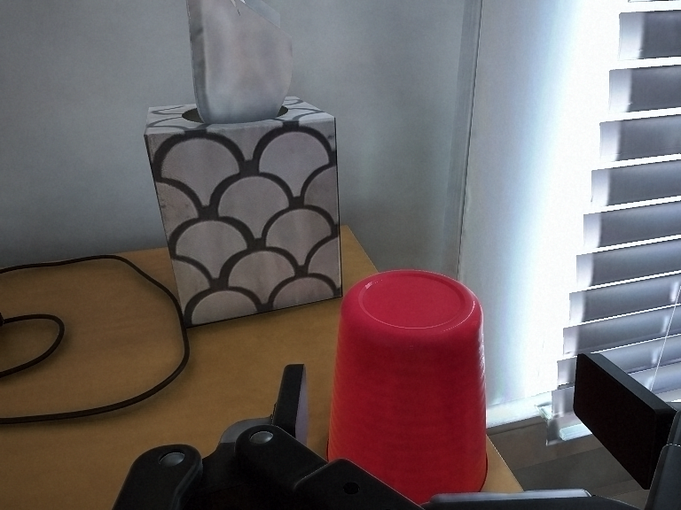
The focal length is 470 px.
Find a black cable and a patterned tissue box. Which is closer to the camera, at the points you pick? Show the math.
Black cable: pixel (161, 385), depth ≈ 26.0 cm
Patterned tissue box: pixel (278, 206), depth ≈ 30.6 cm
Depths: 26.0 < 30.6
Answer: black cable
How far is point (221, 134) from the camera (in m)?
0.276
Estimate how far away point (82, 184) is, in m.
0.445
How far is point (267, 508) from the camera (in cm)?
10.4
